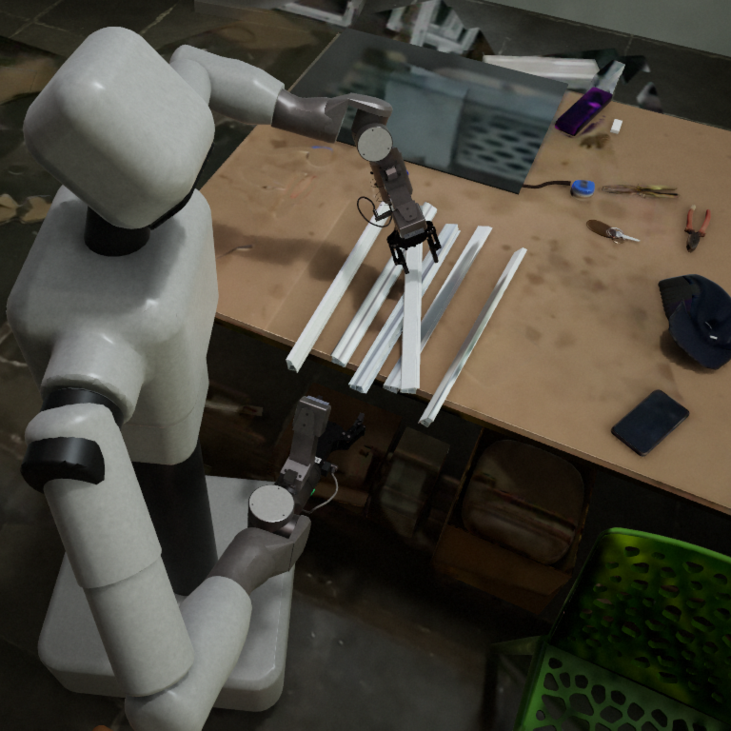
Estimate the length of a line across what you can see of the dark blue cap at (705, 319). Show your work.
Actual size ≈ 18.5 cm
Edges: (683, 275), (727, 362)
Size in the image = √((727 − 683)² + (362 − 275)²) = 97 px
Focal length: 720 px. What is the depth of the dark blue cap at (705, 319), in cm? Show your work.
Distance from the camera = focal length × actual size ÷ size in the image = 720 × 18.5 ÷ 97 = 137.3 cm
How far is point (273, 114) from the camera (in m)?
1.212
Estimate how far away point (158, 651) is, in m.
0.720
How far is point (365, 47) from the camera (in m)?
2.024
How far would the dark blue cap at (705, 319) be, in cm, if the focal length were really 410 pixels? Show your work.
Distance from the camera = focal length × actual size ÷ size in the image = 410 × 18.5 ÷ 97 = 78.2 cm
